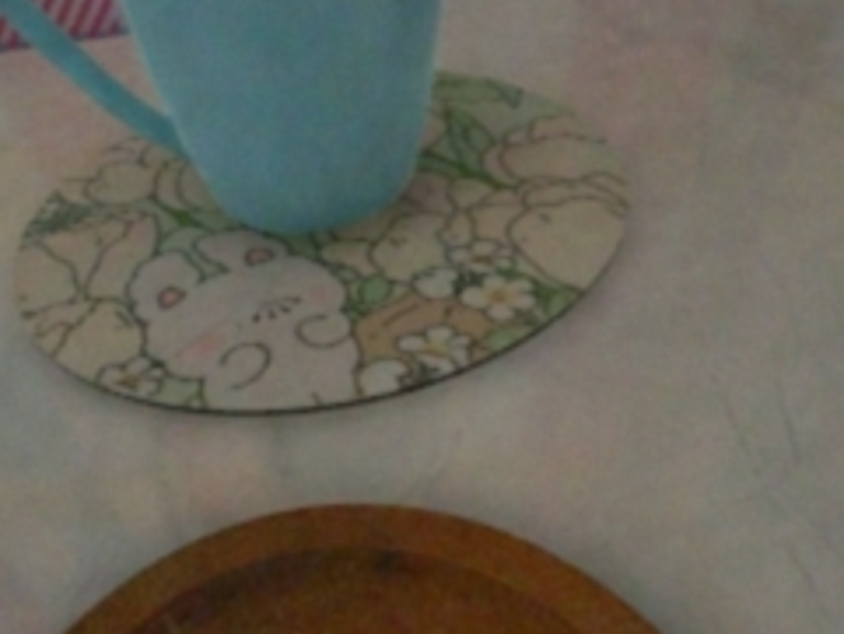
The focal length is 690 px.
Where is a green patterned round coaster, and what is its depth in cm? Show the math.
Position in the image: (425, 271)
Edge pixels: (17, 313), (630, 192)
Size in pixels = √((630 - 17)² + (313 - 192)²) = 625 px
Real size ≈ 17.0 cm
Distance from the camera = focal length × real size / size in pixels = 690 × 17.0 / 625 = 18.8 cm
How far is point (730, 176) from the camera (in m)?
0.191
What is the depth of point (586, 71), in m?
0.248
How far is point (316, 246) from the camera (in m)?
0.190
